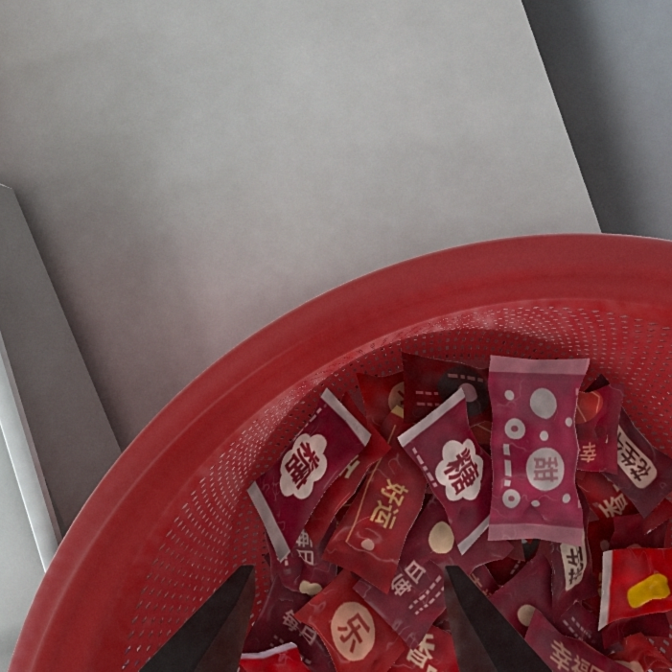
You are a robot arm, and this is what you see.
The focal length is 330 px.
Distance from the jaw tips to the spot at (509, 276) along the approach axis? Close to 0.7 centimetres.
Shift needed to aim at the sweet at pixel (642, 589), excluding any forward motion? It needs 16.2 centimetres right and 8.3 centimetres down.
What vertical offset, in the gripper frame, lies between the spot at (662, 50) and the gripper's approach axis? About 23.3 centimetres up.
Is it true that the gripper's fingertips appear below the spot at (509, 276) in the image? Yes.
